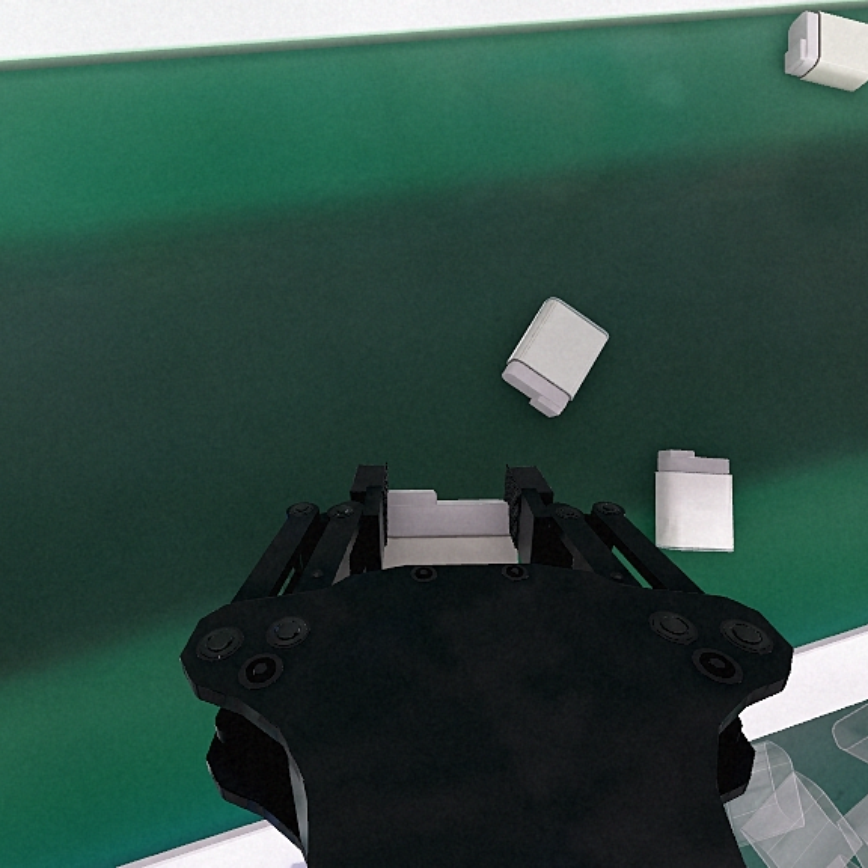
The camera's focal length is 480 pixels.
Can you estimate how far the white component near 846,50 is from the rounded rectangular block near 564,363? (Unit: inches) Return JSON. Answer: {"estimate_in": 11.8}
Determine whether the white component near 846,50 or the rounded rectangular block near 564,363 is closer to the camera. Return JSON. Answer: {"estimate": "rounded rectangular block"}
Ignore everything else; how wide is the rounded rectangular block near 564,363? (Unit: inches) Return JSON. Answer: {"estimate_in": 1.6}
